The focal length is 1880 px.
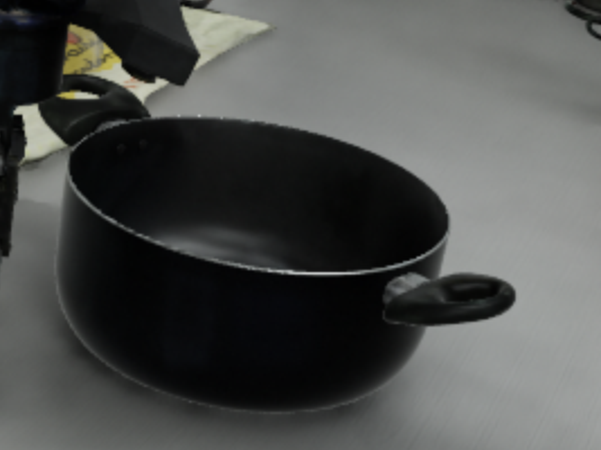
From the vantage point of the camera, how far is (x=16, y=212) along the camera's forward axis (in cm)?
134.2

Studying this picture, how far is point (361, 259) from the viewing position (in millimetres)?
1289

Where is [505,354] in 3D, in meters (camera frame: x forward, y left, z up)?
(1.262, -0.138, -0.087)

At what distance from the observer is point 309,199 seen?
130.1 cm

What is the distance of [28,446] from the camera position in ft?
3.46

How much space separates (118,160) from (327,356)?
0.772 feet

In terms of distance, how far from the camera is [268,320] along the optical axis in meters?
1.08

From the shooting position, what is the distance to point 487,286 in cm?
109.4

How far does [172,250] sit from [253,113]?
55.3cm

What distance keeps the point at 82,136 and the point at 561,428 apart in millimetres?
367

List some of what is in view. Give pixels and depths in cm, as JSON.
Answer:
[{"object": "black pot", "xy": [210, 313], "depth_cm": 107.8}]

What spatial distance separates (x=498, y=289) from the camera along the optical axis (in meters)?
1.09

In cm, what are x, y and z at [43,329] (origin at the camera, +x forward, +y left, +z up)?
(118.5, 16.1, -6.6)

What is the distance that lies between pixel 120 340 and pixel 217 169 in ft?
0.72

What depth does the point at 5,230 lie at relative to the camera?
3.219 ft
